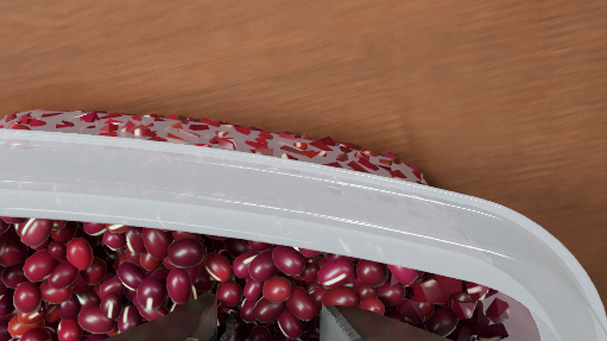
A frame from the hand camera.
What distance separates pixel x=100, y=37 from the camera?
7.0 inches

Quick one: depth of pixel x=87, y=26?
6.9 inches

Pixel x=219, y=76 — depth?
7.3 inches

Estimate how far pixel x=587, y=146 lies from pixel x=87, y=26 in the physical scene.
5.3 inches

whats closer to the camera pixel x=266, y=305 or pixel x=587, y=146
pixel x=266, y=305

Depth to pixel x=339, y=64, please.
7.3 inches

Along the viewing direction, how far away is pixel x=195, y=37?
7.1 inches

